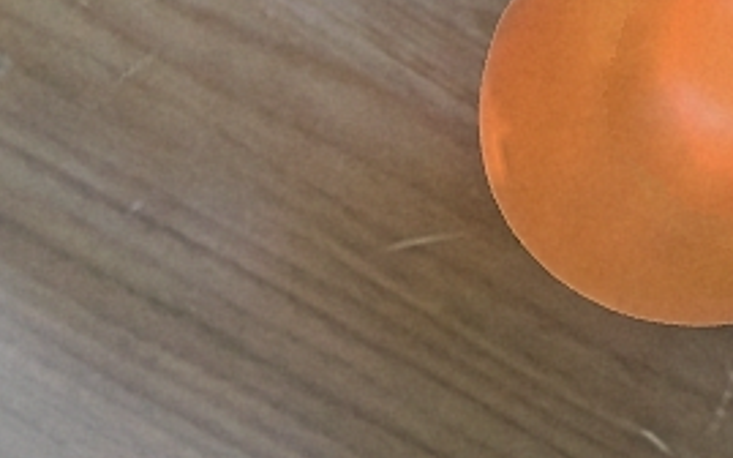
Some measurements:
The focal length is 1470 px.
Input: Let me know whether point 113,61 is farther from the camera than 50 cm. Return JSON.
Output: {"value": false}
Input: Now determine: point 53,20 or the orange ball at 666,44, which is farther from the camera? Return JSON.
Output: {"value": "point 53,20"}
Input: Tell me the distance from the camera to point 704,162. Report lengths in centimeters. Return JSON.
Output: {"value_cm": 23.9}
Input: Given 16 cm, is point 707,99 nearer the camera than that? Return JSON.
Output: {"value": false}
Input: Determine the distance from point 28,383 to the orange ball at 666,44. Report lengths in centimeters. Return JSON.
Output: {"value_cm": 14.2}
Input: So how far away from us is point 450,418 in this picture? Report lengths in centimeters. Return JSON.
Output: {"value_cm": 31.0}
Input: please estimate depth for point 28,383
Report lengths in centimeters. Return JSON.
Output: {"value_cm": 29.6}
Input: How far back from the lens is point 39,342? Report lengths in centimeters. Return JSON.
Output: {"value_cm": 29.6}
